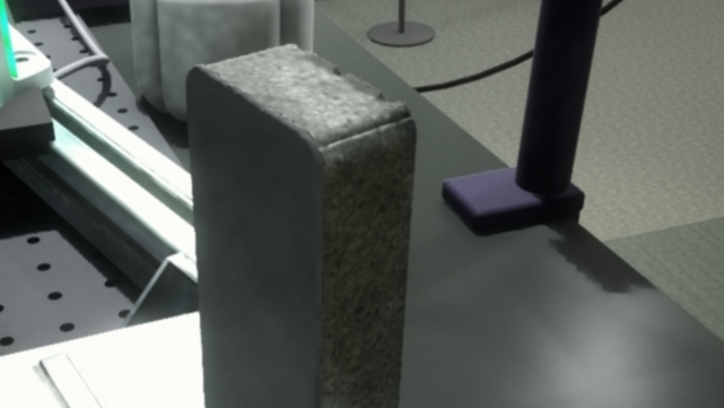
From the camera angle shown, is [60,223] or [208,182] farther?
[60,223]

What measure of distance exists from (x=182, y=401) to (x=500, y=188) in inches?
10.46

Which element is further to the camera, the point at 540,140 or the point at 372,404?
the point at 540,140

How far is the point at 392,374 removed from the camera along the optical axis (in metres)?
0.27

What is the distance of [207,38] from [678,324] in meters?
0.29

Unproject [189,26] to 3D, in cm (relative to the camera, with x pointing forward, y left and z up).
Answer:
(59.8, 9.5, 9.8)

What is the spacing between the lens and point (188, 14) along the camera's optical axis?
595mm

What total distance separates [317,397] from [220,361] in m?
0.04

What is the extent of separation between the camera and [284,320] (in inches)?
10.02

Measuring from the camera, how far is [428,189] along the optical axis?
0.58 metres

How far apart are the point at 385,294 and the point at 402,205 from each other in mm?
24

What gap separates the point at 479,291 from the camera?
1.642 feet

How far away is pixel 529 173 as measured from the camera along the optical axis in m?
0.55

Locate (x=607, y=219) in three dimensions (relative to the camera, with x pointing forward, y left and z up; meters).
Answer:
(2.045, -0.453, -0.030)

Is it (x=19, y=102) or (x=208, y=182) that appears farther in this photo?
(x=19, y=102)

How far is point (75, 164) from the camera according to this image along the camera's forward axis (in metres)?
0.49

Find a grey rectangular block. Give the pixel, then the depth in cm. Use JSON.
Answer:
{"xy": [281, 170], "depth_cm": 23.4}

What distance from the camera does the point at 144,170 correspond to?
0.49 meters
